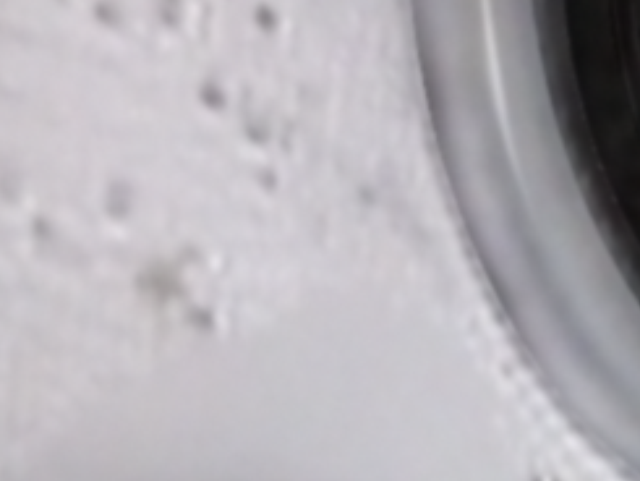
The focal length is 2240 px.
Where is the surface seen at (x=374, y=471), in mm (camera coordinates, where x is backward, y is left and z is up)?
(-260, -6, -27)

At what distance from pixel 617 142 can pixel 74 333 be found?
0.259 feet

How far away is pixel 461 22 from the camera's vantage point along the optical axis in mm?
272

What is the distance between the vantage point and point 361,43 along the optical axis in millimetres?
269

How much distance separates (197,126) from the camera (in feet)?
0.816

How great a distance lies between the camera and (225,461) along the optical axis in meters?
0.244

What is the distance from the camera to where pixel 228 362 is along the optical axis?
24.7cm

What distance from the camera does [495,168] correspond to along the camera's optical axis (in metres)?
0.272

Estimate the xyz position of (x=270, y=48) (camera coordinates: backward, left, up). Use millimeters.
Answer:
(-258, 6, 22)

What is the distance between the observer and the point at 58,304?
23.2 cm

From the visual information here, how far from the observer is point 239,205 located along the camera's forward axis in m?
0.251

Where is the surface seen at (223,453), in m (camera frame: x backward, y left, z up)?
(-0.244, 0.010, -0.023)

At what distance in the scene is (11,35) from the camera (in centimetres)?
23.3
